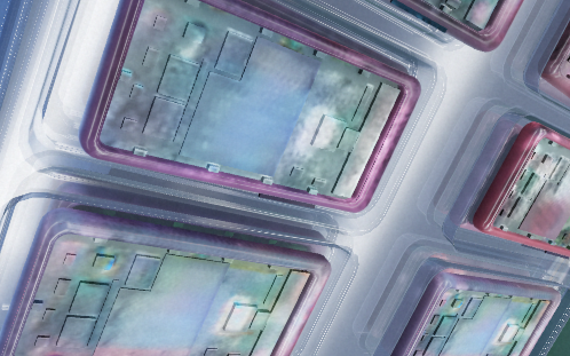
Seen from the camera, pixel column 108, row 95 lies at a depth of 16.6 cm.
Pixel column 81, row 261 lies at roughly 19.0 cm from the camera.
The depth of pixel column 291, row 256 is 22.9 cm.
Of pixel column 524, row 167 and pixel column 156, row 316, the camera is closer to pixel column 156, row 316.
